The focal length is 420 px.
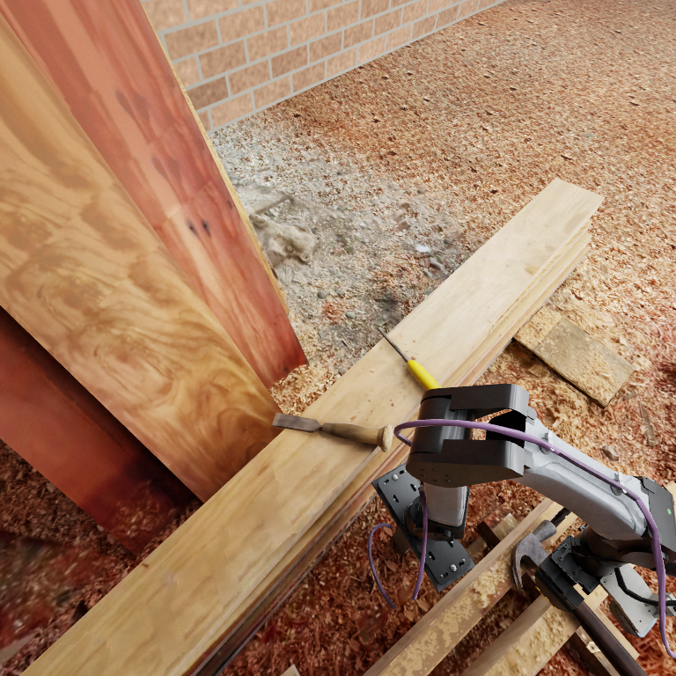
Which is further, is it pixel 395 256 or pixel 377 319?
pixel 395 256

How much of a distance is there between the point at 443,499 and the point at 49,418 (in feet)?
2.219

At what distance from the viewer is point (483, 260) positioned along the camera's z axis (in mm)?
1118

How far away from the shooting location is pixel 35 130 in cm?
60.7

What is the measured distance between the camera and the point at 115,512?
2.782 ft

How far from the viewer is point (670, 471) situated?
102.8cm

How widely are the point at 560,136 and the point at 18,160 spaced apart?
2.103m

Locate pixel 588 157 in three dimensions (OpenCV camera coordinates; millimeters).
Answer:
(1098, -790, 1834)

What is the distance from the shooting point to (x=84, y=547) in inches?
35.70

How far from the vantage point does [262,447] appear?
39.53 inches

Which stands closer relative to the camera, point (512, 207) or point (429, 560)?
point (429, 560)

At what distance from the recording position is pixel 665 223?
1590mm

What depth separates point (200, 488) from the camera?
0.910m

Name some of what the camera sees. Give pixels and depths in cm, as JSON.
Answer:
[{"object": "wooden handled chisel", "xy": [347, 429], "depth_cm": 79.6}, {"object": "wood block", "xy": [492, 524], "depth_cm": 91.2}, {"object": "light wide wooden plank", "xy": [257, 517], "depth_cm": 73.1}, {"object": "flat wooden board", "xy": [599, 373], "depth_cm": 113.5}]

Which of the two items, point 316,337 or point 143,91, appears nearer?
point 143,91

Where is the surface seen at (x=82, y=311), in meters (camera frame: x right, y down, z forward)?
(-0.423, -0.044, 0.692)

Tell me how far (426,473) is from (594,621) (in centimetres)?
49.0

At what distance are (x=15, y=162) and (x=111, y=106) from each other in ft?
0.680
